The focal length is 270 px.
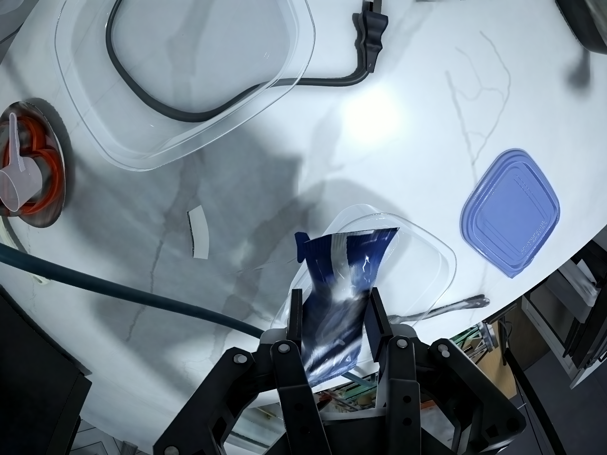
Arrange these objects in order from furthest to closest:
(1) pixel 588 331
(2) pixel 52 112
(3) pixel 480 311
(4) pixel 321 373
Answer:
(1) pixel 588 331 → (3) pixel 480 311 → (2) pixel 52 112 → (4) pixel 321 373

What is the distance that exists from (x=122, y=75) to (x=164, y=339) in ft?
1.032

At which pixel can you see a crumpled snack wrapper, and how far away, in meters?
(342, 293), 0.118 meters

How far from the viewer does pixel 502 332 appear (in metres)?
0.625

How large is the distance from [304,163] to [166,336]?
284mm

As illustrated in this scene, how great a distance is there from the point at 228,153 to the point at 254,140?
0.023 metres

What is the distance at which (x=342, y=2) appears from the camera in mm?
149

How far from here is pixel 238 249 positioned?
0.246m

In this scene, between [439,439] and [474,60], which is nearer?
[474,60]

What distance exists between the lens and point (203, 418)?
73mm

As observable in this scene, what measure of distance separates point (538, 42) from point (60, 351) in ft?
2.861

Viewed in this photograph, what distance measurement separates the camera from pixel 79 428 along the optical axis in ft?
1.853

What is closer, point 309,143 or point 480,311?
point 309,143

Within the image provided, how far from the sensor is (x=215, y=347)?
1.045 ft

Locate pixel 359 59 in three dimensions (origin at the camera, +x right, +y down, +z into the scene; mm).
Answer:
(41, -125, 171)

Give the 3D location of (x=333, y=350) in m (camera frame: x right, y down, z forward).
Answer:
(0.017, 0.070, 0.143)

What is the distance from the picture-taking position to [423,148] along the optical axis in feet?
0.675

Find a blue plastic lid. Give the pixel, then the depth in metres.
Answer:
(526,217), 0.237 metres

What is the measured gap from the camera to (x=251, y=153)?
0.204 metres
